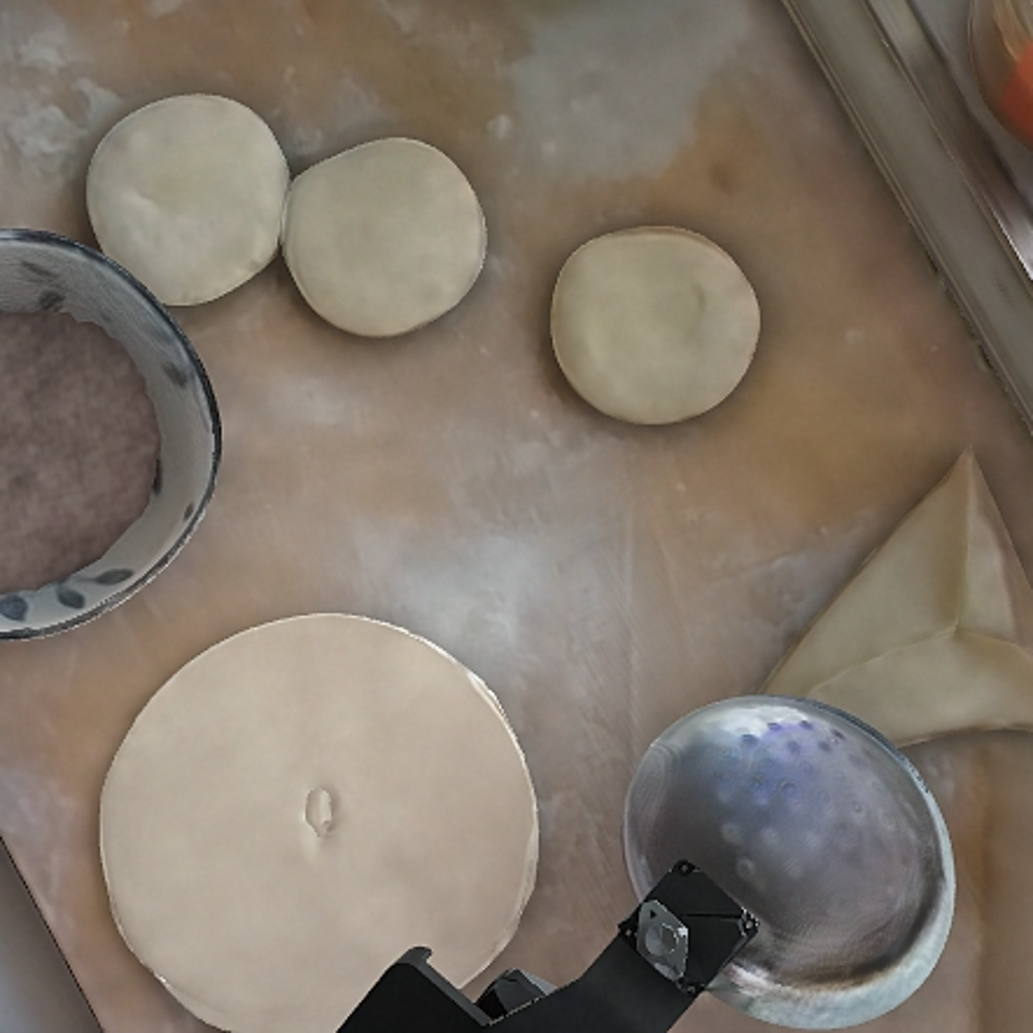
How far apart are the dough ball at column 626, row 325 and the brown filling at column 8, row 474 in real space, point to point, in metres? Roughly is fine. around 0.2 m
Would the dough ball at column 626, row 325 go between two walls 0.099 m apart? yes
